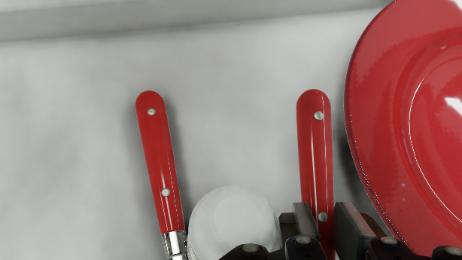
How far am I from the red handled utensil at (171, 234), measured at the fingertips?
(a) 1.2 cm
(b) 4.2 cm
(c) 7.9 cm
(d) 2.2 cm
(c) 7.9 cm
